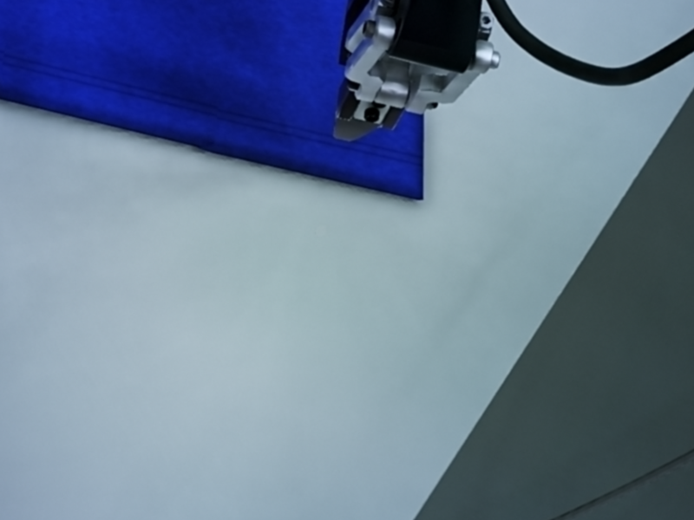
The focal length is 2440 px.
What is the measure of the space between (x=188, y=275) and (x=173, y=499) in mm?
95

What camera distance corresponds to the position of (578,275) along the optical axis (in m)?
1.427

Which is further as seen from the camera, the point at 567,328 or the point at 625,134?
the point at 567,328

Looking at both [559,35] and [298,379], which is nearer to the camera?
[298,379]

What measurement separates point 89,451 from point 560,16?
311mm

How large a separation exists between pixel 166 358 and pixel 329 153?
11.8cm

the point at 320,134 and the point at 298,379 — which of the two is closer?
the point at 298,379

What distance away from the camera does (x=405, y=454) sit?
2.712 feet

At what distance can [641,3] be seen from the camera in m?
1.014

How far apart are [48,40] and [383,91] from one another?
0.530ft

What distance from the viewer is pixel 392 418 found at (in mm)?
835

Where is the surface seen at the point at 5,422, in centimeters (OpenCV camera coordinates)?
(-11.0, 5.2, 78.5)

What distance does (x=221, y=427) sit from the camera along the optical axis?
0.810m

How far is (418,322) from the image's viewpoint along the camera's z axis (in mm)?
866

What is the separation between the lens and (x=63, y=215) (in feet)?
2.778

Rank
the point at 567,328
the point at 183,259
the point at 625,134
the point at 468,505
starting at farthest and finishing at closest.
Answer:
the point at 468,505, the point at 567,328, the point at 625,134, the point at 183,259

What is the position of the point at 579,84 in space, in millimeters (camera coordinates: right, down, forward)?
(92, -70, 971)

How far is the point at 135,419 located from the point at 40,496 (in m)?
0.047

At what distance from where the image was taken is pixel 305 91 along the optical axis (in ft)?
2.999

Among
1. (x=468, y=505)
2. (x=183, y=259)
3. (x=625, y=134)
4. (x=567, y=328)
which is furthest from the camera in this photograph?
(x=468, y=505)

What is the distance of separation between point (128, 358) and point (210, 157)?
0.332 feet

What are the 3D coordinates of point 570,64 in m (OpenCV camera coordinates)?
(0.063, -0.056, 0.695)

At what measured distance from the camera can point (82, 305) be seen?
0.824 metres
